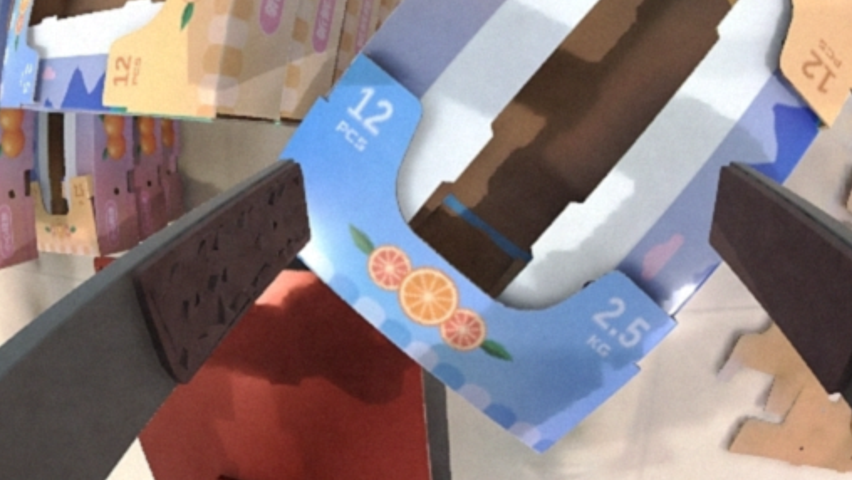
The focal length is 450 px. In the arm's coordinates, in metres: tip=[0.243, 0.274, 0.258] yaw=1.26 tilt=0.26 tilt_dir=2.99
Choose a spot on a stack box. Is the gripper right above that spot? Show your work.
Stack box: at (611, 165)
Going straight down, the gripper lands at: (523, 170)
Gap right in the picture: about 0.066 m
Gap up in the picture: about 0.006 m
Picture right, in the arm's axes = (cos(yaw), sin(yaw)) = (cos(1.26), sin(1.26)) = (0.306, 0.952)
Picture up, in the arm's axes = (-sin(yaw), cos(yaw)) = (-0.952, 0.306)
Move = gap right * picture right + gap up * picture up = 0.066 * (0.306, 0.952) + 0.006 * (-0.952, 0.306) = (0.014, 0.065) m
New position = tip + move = (0.243, 0.274) + (0.014, 0.065) = (0.257, 0.339) m
Length of the move = sqrt(0.014^2 + 0.065^2) = 0.066 m
Lined up (within 0.02 m)? 0.066 >= 0.02, so no
